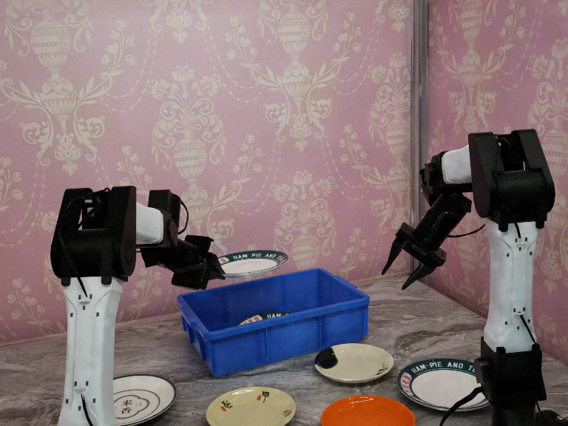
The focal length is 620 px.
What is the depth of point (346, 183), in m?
1.625
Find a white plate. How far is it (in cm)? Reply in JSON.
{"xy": [246, 266], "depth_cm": 132.7}
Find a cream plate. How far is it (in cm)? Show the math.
Pixel: (342, 367)
Edge pixels: (314, 363), (394, 363)
Size in pixels = 394 − 314 = 80 px
Actual size ≈ 15.1 cm
Depth = focal length × actual size / size in pixels = 620 × 15.1 / 80 = 117.0 cm
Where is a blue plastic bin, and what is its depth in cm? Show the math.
Pixel: (205, 319)
Edge pixels: (187, 337), (369, 301)
Size in pixels = √((369 − 187)² + (337 − 301)²) = 186 px
Actual size ≈ 39.6 cm
Depth = focal length × actual size / size in pixels = 620 × 39.6 / 186 = 132.0 cm
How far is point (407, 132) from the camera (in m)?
1.653
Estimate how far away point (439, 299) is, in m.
1.523
